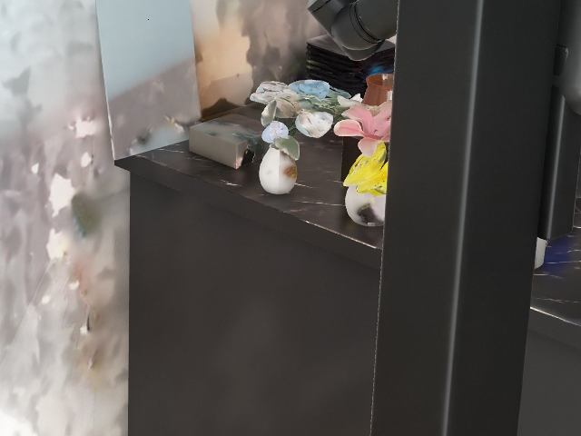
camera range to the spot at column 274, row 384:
3.68m
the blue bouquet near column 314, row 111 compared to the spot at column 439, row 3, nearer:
The spot at column 439, row 3
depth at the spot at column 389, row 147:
2.63m
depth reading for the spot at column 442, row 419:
2.68m
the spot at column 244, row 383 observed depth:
3.74m
